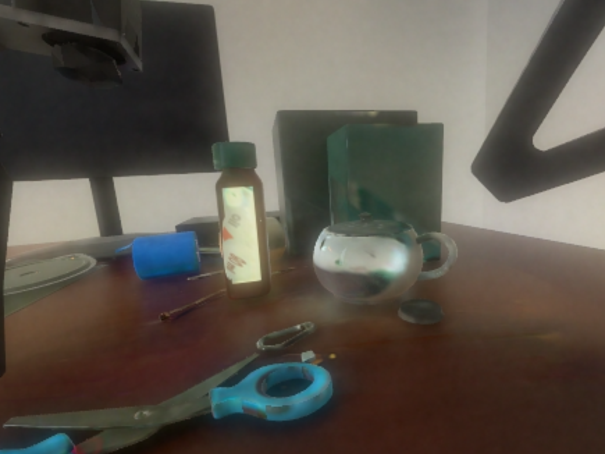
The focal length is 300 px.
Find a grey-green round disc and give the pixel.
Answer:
(25, 277)

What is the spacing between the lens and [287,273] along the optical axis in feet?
1.092

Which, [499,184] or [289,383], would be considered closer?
[499,184]

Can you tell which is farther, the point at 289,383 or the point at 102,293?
the point at 102,293

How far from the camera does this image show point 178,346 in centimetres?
19.6

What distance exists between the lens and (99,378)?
17.1 cm

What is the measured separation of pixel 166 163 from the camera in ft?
1.914

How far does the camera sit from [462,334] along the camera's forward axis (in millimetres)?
168

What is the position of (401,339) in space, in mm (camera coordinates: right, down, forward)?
(61, 68, 172)

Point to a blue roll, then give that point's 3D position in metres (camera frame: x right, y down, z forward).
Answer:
(175,251), at (-0.134, 0.027, 0.345)

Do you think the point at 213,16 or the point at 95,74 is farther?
the point at 213,16

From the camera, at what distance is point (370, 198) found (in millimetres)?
301

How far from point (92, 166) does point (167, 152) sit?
123 millimetres

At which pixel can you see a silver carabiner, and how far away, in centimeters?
(305, 325), 19.8 centimeters

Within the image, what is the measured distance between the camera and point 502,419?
106 mm

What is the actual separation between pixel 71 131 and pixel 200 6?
31.0 centimetres

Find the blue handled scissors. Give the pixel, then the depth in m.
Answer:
[50,453], 0.110 m

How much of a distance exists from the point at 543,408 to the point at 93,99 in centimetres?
69.4

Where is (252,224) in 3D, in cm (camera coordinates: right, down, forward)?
(-3.8, -0.1, 25.4)

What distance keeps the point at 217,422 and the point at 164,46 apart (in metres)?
0.619

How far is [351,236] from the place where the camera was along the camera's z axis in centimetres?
21.5

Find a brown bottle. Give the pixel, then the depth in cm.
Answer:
(234, 197), 25.0 cm
